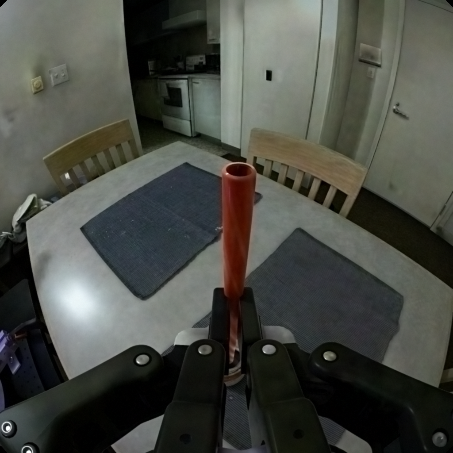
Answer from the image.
Along the line the hand is pointing, how far ahead of the fingertips does the table mat at (155,239) lie? 15.3 inches
Could you tell me how far to the left or right the table mat at (155,239) is from the fingers? left by 6.9 inches
